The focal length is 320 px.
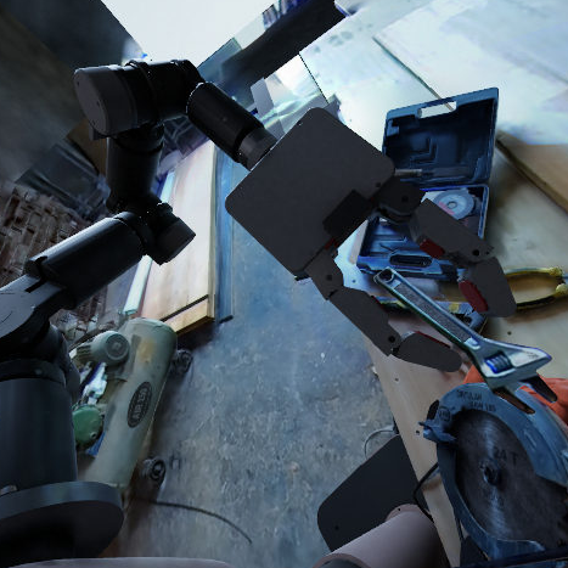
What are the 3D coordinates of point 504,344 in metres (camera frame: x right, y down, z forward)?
(0.193, 0.050, 0.281)

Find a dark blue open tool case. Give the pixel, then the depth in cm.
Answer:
[460,127], 78.2 cm

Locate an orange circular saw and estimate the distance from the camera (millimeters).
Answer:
[493, 454], 423 millimeters

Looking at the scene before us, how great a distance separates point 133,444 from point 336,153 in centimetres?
192.2

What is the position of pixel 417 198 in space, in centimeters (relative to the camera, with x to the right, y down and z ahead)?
(12.3, -8.2, 29.0)

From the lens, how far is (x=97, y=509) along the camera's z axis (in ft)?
0.880

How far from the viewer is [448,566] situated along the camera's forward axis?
90.3 centimetres

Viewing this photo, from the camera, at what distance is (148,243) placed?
0.505m

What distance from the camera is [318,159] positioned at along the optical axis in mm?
311

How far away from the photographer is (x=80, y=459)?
63.68 inches

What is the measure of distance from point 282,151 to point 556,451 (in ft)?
1.379

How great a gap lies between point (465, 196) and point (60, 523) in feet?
2.795

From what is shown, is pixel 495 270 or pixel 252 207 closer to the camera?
pixel 495 270

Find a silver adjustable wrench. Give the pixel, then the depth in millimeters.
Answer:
(494, 363), 279 millimeters

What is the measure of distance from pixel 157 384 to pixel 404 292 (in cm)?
178.6

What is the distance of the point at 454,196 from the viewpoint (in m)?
0.738

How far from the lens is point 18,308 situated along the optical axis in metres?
0.364

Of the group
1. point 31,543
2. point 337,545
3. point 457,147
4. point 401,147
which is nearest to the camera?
point 31,543

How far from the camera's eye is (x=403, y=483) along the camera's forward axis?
1038mm

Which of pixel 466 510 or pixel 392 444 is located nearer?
pixel 466 510
